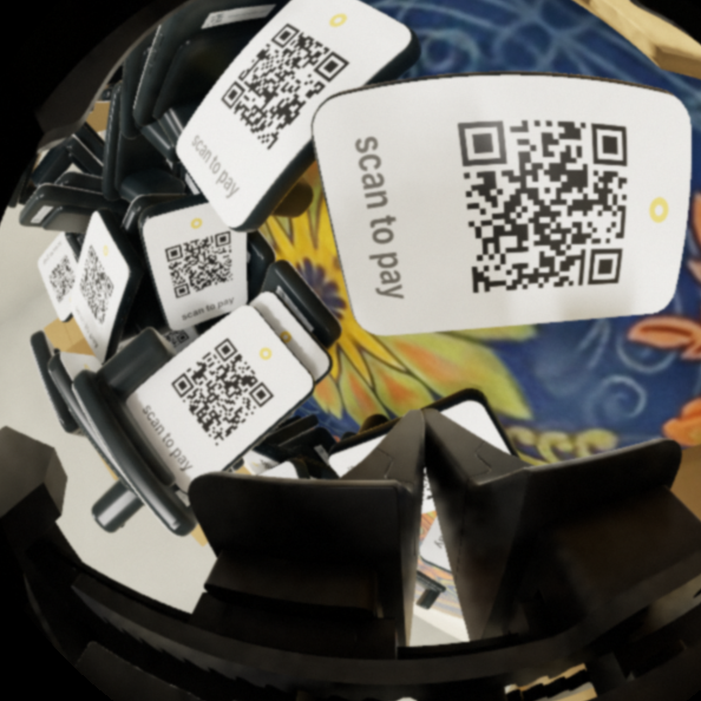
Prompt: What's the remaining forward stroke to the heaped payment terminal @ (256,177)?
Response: 3 inches

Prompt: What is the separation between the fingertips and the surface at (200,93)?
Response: 12 inches

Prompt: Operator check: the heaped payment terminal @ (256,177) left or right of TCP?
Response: Left

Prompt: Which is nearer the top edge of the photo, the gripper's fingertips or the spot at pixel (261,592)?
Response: The gripper's fingertips

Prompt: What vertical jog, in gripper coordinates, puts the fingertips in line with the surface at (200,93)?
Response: 8 inches up

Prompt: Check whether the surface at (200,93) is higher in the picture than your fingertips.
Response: Yes

